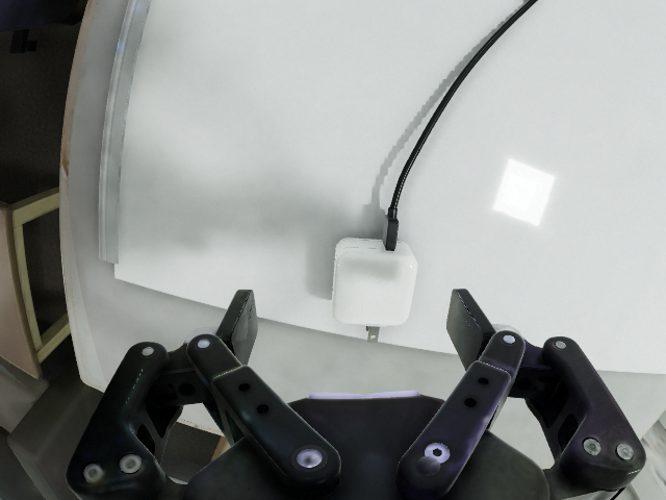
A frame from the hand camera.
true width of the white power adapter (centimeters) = 4.4
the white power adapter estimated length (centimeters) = 6.3
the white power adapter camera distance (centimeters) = 18.3
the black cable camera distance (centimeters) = 15.9
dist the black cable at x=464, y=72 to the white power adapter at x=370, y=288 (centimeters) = 12.9
